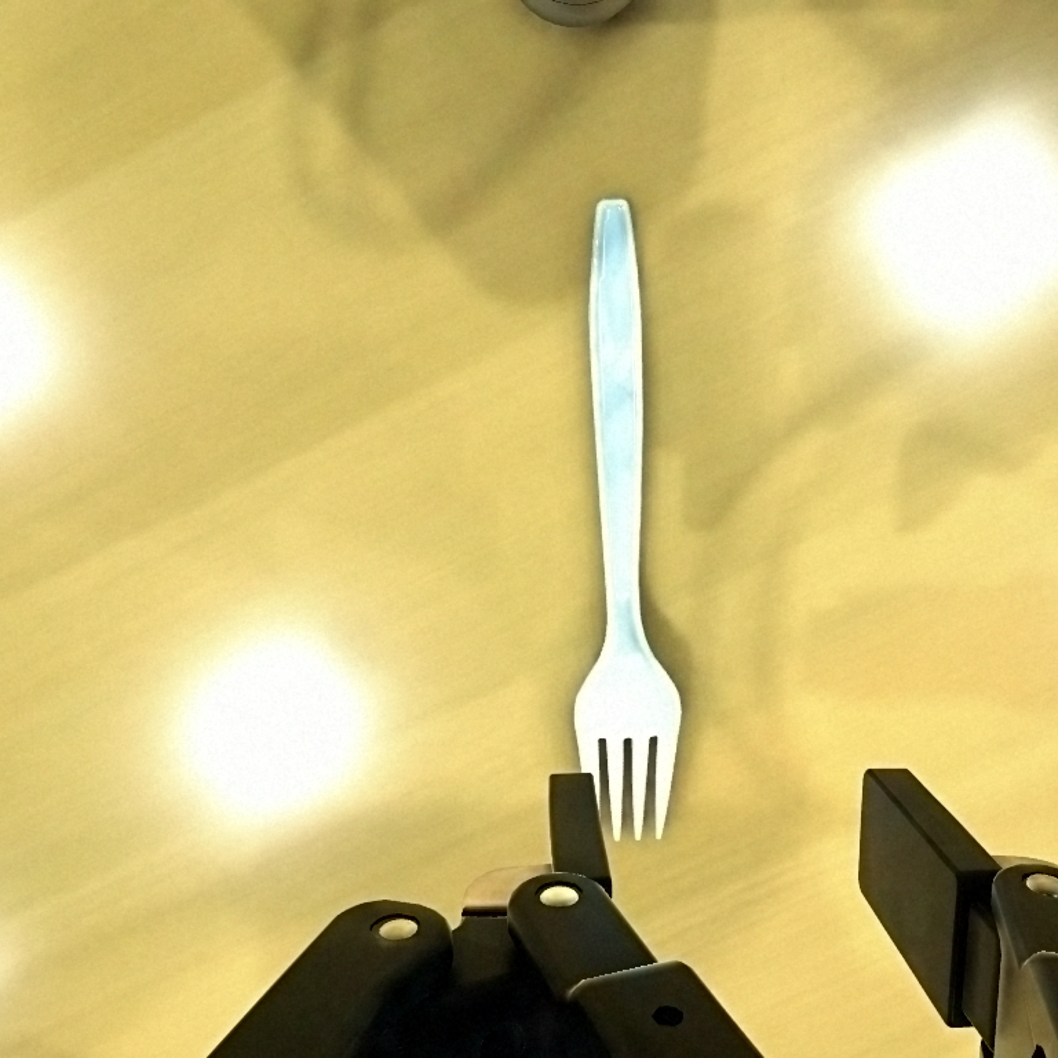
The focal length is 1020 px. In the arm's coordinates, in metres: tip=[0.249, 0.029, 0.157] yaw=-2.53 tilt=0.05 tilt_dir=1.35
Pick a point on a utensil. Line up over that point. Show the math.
Utensil: pixel (637, 689)
Going straight down, the gripper lands at: (666, 643)
Gap right in the image ≈ -0.009 m
Gap up in the image ≈ -0.006 m
Image right, in the arm's axes = (cos(yaw), sin(yaw)) = (cos(-2.53), sin(-2.53)) = (-0.819, -0.574)
Image up, in the arm's axes = (-sin(yaw), cos(yaw)) = (0.574, -0.819)
Move = gap right × image right + gap up × image up = -0.009 × (-0.819, -0.574) + (-0.006) × (0.574, -0.819) = (0.004, 0.010) m
New position = tip + move = (0.249, 0.029) + (0.004, 0.010) = (0.253, 0.039) m
Distance to move = √(0.004² + 0.010²) = 0.011 m
Already lined up (within 0.02 m)? 0.011 < 0.02, so yes
